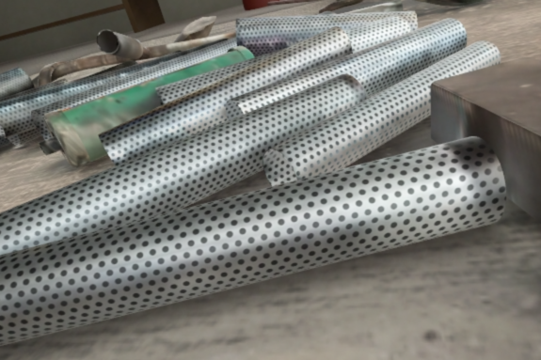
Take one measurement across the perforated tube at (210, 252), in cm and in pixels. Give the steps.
Physical size ~ 3.9 cm
Edge pixels: (199, 205), (220, 291)
Apparent size = sqrt((220 - 199)**2 + (291 - 205)**2) = 89 px
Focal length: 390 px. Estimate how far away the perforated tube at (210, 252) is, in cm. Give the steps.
Depth = focal length * physical size / apparent size = 390 * 3.9 / 89 = 17.1 cm
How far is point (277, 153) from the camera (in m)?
0.245
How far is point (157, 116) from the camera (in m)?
0.322
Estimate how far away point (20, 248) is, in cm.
20.2
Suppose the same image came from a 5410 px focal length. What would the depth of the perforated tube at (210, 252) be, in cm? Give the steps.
Depth = focal length * physical size / apparent size = 5410 * 3.9 / 89 = 237.1 cm
